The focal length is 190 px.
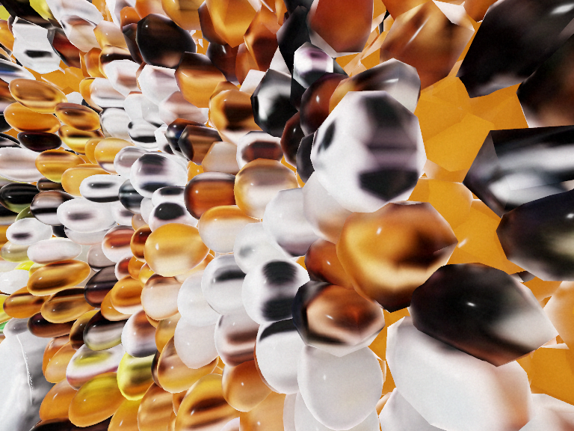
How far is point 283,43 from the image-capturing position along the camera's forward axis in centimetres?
10.4

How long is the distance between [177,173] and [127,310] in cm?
13.6

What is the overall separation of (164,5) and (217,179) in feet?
0.507

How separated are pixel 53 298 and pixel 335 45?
1.068 feet

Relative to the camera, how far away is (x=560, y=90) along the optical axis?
0.062 m

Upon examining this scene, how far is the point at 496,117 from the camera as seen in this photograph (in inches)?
3.27

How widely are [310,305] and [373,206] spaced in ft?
0.157

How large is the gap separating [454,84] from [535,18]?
0.023 meters

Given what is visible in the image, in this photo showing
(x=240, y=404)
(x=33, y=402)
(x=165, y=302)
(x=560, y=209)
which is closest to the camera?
(x=560, y=209)

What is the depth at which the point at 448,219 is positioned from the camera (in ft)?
0.275

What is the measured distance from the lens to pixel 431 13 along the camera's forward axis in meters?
0.073

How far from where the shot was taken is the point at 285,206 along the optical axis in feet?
0.318

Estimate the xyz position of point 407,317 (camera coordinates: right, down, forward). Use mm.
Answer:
(51, 43, 79)

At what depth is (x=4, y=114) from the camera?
20.3cm

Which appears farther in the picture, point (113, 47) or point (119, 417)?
point (113, 47)

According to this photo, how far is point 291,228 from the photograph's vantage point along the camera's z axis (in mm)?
95

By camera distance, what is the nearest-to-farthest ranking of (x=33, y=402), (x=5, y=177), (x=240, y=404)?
1. (x=240, y=404)
2. (x=33, y=402)
3. (x=5, y=177)

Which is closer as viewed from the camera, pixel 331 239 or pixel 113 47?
pixel 331 239

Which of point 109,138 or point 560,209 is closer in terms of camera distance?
point 560,209

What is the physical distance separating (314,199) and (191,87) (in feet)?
0.533

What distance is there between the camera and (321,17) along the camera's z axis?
84 millimetres

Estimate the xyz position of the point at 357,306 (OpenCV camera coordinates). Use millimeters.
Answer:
(28, 36, 73)

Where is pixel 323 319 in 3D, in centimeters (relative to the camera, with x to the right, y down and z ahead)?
(1.5, 4.1, 7.3)
